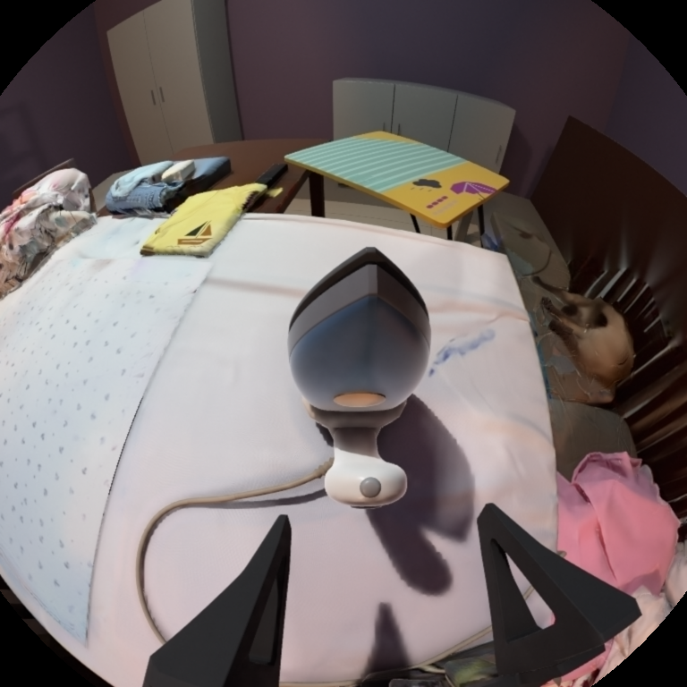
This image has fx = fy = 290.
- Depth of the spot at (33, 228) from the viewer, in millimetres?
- Close to 356 millimetres.
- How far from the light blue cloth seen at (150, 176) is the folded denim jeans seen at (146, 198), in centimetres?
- Approximately 7.6 centimetres.
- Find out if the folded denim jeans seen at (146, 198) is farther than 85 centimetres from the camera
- no
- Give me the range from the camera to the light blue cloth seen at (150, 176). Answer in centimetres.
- I'd estimate 45.9 centimetres.
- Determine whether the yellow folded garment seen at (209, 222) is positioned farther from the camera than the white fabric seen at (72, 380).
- yes
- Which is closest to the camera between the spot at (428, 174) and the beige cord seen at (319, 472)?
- The beige cord seen at (319, 472) is closer to the camera.
